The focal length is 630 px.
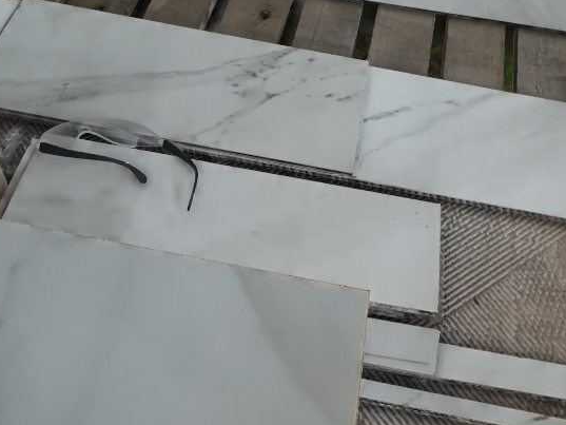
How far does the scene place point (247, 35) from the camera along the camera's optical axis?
3.051ft

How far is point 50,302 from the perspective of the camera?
35.4 cm

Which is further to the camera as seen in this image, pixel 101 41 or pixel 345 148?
pixel 101 41

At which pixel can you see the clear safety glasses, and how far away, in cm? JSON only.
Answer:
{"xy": [57, 139], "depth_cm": 70.1}

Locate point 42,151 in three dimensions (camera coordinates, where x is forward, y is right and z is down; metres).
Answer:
(0.645, -0.247, -0.063)

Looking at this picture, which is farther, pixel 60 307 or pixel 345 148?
pixel 345 148

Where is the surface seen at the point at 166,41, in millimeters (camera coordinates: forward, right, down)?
(851, -158, -231)

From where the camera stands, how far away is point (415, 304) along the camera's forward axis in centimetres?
65.3

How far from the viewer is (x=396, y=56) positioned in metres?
0.923

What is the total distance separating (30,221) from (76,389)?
1.257 feet

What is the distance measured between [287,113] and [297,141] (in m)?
0.048

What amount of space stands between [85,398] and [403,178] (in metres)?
0.524

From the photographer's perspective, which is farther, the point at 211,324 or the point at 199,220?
the point at 199,220

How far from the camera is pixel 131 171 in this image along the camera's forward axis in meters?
0.713

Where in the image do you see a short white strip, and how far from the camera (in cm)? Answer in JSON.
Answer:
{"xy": [416, 343], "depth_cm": 64.1}

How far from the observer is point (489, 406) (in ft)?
2.057

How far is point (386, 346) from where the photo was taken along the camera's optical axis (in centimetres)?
63.7

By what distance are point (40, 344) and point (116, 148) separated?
42.0cm

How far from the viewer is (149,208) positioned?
0.688 m
